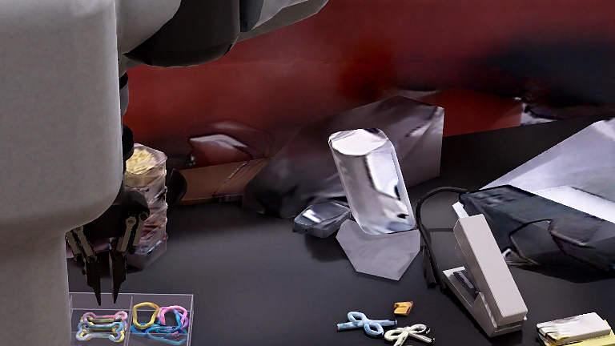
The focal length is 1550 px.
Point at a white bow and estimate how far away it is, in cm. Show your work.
Position in the image: (395, 330)
Edge pixels: (384, 335), (427, 333)
Size in the image = sqrt((427 - 384)**2 + (335 - 333)**2) = 43 px
Real size ~ 4.9 cm
Depth = focal length * real size / size in the image = 1550 * 4.9 / 43 = 176.6 cm
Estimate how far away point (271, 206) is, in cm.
191.1
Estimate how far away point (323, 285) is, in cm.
179.7
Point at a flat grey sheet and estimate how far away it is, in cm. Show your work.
Position in the image: (390, 259)
Edge pixels: (341, 245), (415, 255)
Size in the image = sqrt((415 - 341)**2 + (255 - 245)**2) = 75 px
Real size ~ 9.0 cm
Depth = focal length * real size / size in the image = 1550 * 9.0 / 75 = 186.0 cm
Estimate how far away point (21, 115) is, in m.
1.097
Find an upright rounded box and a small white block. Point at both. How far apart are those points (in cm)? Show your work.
Upright rounded box: pixel (376, 205), depth ~ 183.6 cm
Small white block: pixel (553, 328), depth ~ 170.7 cm
Offset across the image ~ 23.1 cm
Depth offset = 183.6 - 170.7 = 12.9 cm
Total distance = sqrt(offset across the image**2 + depth offset**2) = sqrt(23.1**2 + 12.9**2) = 26.5 cm
